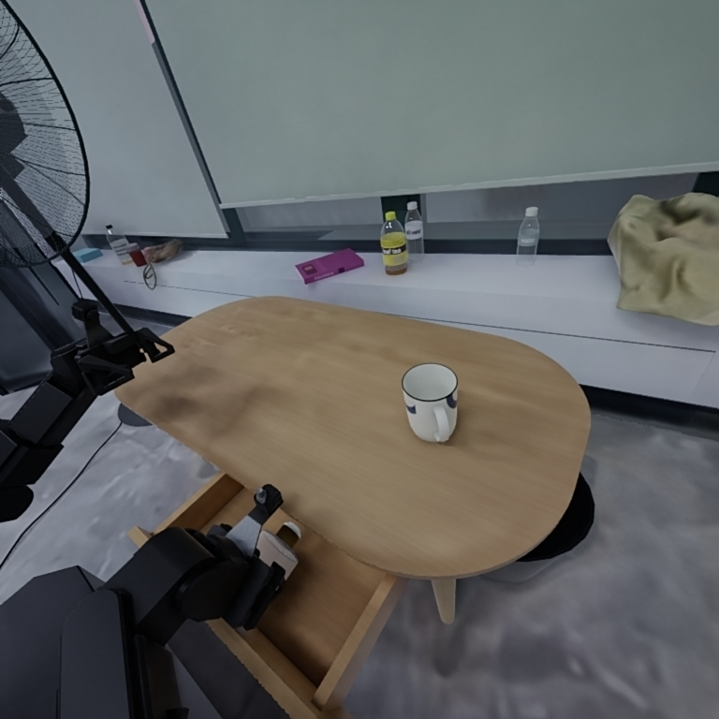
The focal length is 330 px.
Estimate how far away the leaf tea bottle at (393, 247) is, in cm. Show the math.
Real size: about 20.5 cm
Edge pixels: (389, 211), (397, 275)
Apparent size = sqrt((397 - 389)^2 + (275 - 211)^2) = 64 px
Distance from the camera = focal length * real size / apparent size = 330 * 20.5 / 64 = 105.7 cm
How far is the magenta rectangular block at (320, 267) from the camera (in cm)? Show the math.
Real size: about 25.2 cm
Edge pixels: (298, 275), (359, 256)
Apparent size = sqrt((359 - 298)^2 + (275 - 256)^2) = 64 px
Distance from the camera = focal length * real size / apparent size = 330 * 25.2 / 64 = 129.9 cm
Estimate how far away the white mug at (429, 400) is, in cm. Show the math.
Real size: about 11.8 cm
Edge pixels: (429, 363), (429, 440)
Apparent size = 440 - 363 = 77 px
Distance from the camera = focal length * real size / apparent size = 330 * 11.8 / 77 = 50.6 cm
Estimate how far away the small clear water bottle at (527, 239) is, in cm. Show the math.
Real size: about 17.1 cm
Edge pixels: (524, 266), (532, 207)
Apparent size = sqrt((532 - 524)^2 + (266 - 207)^2) = 60 px
Distance from the camera = focal length * real size / apparent size = 330 * 17.1 / 60 = 94.1 cm
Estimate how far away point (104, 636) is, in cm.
25.5
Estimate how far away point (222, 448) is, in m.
0.572
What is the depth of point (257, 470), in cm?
52.3
